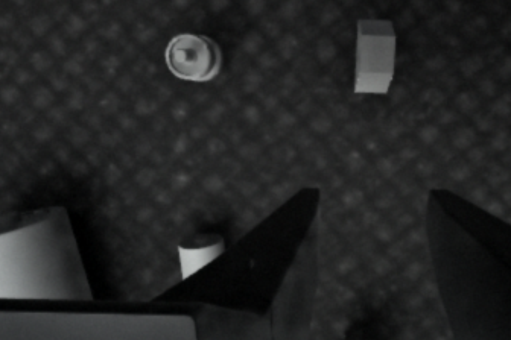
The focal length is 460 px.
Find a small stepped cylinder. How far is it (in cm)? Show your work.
Pixel: (198, 59)
Edge pixels: (166, 56), (223, 56)
Size in the image = 223 − 166 = 57 px
Real size ≈ 1.8 cm
Distance from the camera = focal length × real size / size in the image = 460 × 1.8 / 57 = 14.5 cm
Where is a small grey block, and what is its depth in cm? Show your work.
Pixel: (377, 58)
Edge pixels: (373, 92), (377, 19)
Size in the image = √((377 − 373)² + (92 − 19)²) = 73 px
Real size ≈ 2.1 cm
Distance from the camera = focal length × real size / size in the image = 460 × 2.1 / 73 = 13.2 cm
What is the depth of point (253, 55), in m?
0.150
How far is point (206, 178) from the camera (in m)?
0.156
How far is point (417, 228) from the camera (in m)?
0.157
